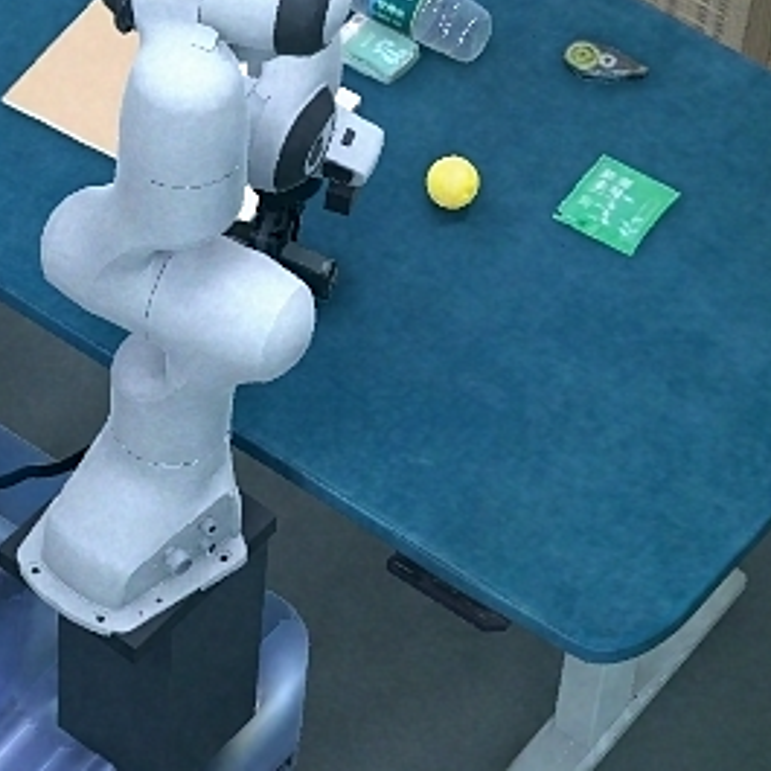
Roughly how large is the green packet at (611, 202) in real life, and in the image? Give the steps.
Actual size ~ 8.8 cm
Edge pixels: (576, 185), (654, 223)
Size in pixels = sqrt((654 - 576)**2 + (223 - 185)**2) = 87 px
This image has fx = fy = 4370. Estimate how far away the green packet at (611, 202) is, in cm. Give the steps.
Depth = focal length * actual size / size in pixels = 4370 * 8.8 / 87 = 442.0 cm
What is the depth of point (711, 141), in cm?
441.2
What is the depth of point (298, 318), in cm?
376.1
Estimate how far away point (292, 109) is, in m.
3.958
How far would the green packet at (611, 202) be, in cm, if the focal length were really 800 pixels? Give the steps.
Depth = focal length * actual size / size in pixels = 800 * 8.8 / 87 = 80.9 cm
